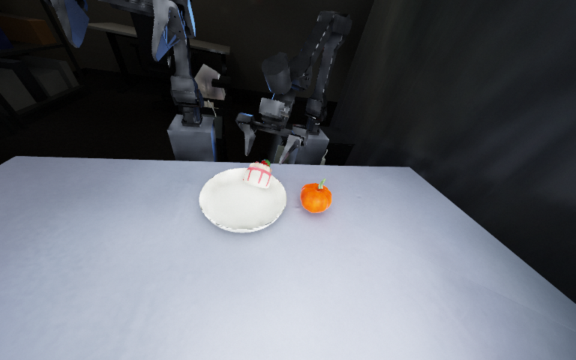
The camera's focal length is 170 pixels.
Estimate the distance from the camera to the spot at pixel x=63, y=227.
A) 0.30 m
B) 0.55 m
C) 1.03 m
A
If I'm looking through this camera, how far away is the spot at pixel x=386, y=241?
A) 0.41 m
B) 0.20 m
A
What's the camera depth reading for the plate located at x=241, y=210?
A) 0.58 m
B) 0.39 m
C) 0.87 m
B
